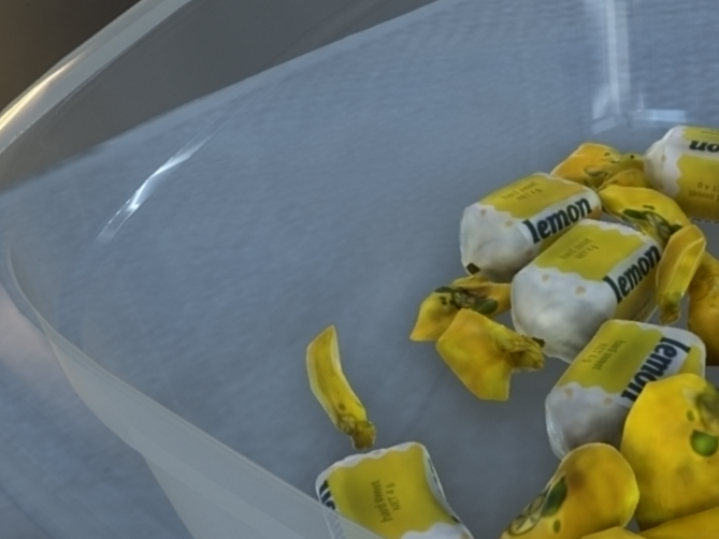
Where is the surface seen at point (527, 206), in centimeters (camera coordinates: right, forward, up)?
(2.4, 16.7, 0.9)

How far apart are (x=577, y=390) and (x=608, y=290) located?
0.021 meters

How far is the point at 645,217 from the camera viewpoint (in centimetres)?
17.0

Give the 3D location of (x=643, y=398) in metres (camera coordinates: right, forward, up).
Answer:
(0.032, 0.127, -0.014)

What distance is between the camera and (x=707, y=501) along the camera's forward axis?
0.128 meters

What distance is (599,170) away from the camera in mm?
184

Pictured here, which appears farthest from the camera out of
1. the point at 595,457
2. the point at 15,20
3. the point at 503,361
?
the point at 15,20

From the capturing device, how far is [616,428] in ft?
0.431

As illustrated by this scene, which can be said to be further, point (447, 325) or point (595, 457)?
point (447, 325)

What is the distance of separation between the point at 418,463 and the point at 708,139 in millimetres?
80

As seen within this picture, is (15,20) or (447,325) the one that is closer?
(447,325)

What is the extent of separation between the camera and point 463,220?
170 mm

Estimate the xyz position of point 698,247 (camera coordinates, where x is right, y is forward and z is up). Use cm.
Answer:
(4.5, 15.0, 0.3)

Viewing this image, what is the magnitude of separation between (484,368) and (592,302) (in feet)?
0.055

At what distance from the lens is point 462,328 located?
0.150 m

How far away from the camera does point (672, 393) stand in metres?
0.128

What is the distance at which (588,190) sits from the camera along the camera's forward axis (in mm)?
171

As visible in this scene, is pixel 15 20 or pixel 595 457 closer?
pixel 595 457

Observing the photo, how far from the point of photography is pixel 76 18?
301mm

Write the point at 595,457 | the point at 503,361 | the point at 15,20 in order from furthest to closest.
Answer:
the point at 15,20, the point at 503,361, the point at 595,457

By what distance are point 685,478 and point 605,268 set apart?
0.036 metres

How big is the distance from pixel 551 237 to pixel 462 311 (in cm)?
2.2

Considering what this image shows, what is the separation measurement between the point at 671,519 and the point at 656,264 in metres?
0.043
